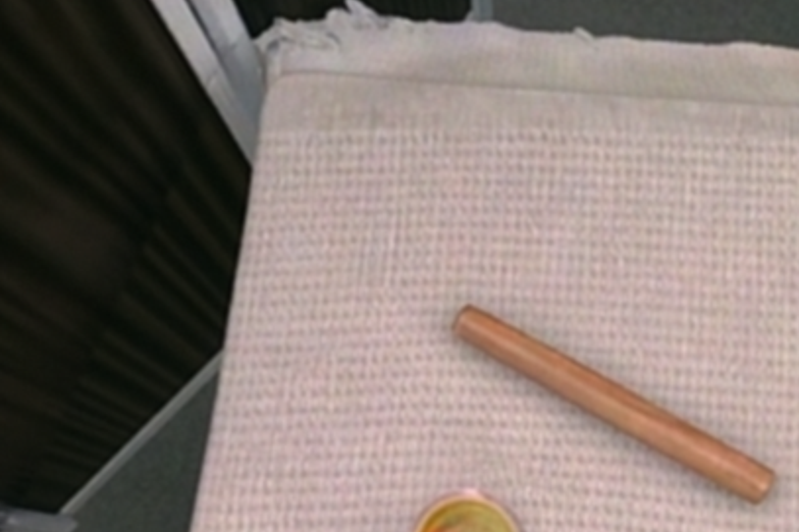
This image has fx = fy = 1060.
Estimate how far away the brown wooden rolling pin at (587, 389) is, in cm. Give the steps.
True size: about 23.9 cm
Endpoints: (457, 317), (768, 490)
Size in pixels = sqrt((768 - 457)^2 + (490 - 317)^2) = 356 px
Depth = focal length * true size / size in pixels = 1060 * 23.9 / 356 = 71.2 cm
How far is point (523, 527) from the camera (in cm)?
72.4
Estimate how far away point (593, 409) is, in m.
0.723
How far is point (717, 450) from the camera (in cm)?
70.5
